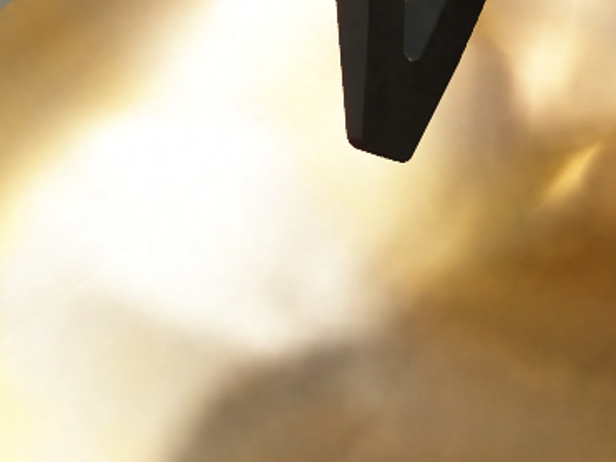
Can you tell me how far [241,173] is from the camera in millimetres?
702

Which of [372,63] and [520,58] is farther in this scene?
[520,58]

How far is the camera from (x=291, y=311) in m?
0.676

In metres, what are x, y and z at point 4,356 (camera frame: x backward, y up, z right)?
(-0.689, -0.031, -0.075)

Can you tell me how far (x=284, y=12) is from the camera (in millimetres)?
724

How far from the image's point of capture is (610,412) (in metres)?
0.634

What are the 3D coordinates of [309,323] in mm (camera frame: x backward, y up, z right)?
(-672, -22, 0)

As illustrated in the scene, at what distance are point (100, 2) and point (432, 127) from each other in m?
0.113

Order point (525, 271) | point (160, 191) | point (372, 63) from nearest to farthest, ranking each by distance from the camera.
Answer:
point (372, 63)
point (525, 271)
point (160, 191)

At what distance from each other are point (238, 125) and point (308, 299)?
58 millimetres

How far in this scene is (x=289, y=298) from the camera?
2.224ft

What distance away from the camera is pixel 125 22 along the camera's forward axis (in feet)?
2.440

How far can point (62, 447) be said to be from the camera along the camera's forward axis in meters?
0.668

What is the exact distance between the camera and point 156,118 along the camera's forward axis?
72.0cm

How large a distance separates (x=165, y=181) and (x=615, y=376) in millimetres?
135

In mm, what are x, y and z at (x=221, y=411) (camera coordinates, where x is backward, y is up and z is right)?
(-664, -43, -21)

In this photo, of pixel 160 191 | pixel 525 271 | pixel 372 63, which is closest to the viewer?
pixel 372 63

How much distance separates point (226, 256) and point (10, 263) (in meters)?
0.058

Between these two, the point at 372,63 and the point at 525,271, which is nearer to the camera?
the point at 372,63

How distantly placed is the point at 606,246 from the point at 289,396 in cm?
8.3

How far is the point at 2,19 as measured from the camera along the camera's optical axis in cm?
76.7

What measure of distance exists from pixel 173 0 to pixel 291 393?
131mm
